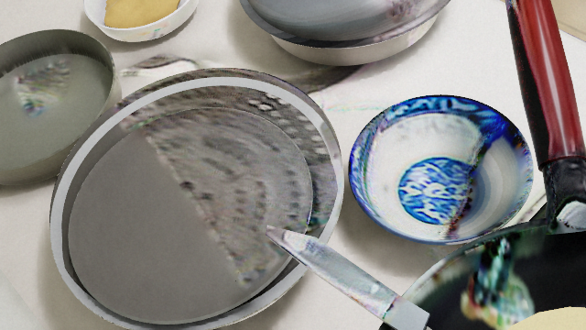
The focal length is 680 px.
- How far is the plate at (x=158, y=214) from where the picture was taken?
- From the lens, the plate at (x=158, y=214) is about 22.7 in away.
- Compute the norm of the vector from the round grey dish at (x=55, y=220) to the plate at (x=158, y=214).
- A string stretched from the round grey dish at (x=55, y=220) to the plate at (x=158, y=214) would measure 4.0 in.
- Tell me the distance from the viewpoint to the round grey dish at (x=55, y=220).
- The estimated depth of the round grey dish at (x=55, y=220) from the camera is 23.8 in.
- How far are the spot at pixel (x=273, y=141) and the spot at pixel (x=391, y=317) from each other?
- The spot at pixel (x=273, y=141) and the spot at pixel (x=391, y=317) sit about 9.2 in from each other.
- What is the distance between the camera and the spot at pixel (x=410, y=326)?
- The scene depth at the spot at pixel (x=410, y=326) is 16.2 in.
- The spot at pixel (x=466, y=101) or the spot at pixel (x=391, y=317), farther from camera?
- Measured from the camera, the farther of the spot at pixel (x=466, y=101) and the spot at pixel (x=391, y=317) is the spot at pixel (x=466, y=101).
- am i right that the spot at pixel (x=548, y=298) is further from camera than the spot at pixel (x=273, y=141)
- no
